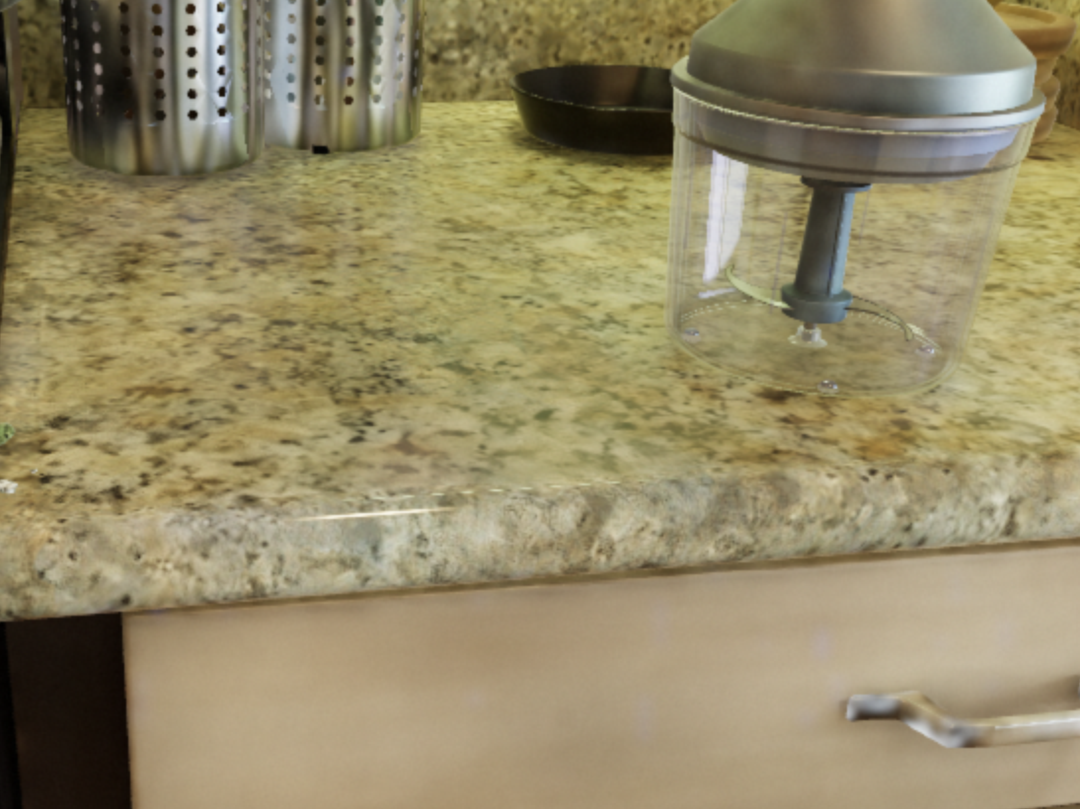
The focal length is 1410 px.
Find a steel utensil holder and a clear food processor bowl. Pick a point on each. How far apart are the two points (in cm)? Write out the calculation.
Steel utensil holder: at (340, 123), depth ≈ 87.7 cm
Clear food processor bowl: at (767, 271), depth ≈ 52.8 cm
Difference in the image plane ≈ 21.4 cm
Depth difference = 87.7 - 52.8 = 34.9 cm
Total distance = sqrt(difference in the image plane^2 + depth difference^2) = sqrt(21.4^2 + 34.9^2) = 40.9 cm
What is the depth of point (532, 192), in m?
0.818
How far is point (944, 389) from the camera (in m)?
0.558
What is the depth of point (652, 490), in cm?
47.5
